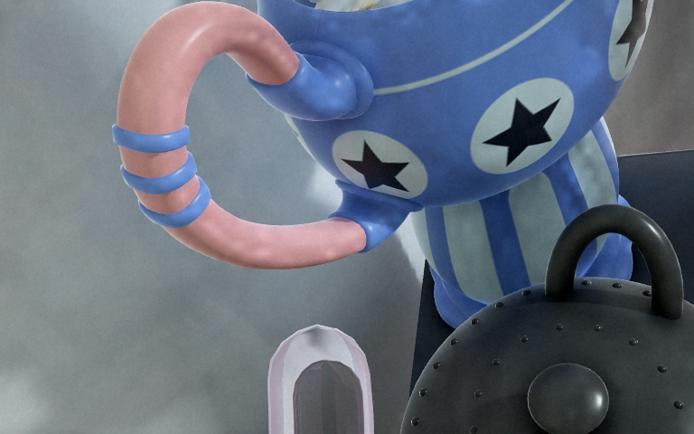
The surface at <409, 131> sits 25.7 centimetres from the camera.
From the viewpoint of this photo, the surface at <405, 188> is 28.0 centimetres away.
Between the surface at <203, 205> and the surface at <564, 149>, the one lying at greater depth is the surface at <564, 149>.
